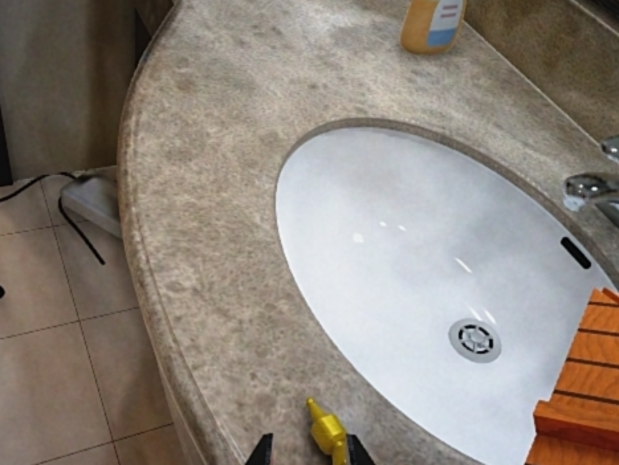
Determine the additional camera distance of the orange soap pump bottle @ (428, 12) over the spot at (571, 456).
59.3 cm

Determine the additional camera distance of the spot at (8, 270) over the spot at (219, 265).
95.9 cm

Determine the additional camera distance of the spot at (0, 221) over the spot at (513, 0).
73.1 cm

Tell me the distance between the spot at (81, 296) and the orange soap pump bottle @ (428, 12).
102.8 cm

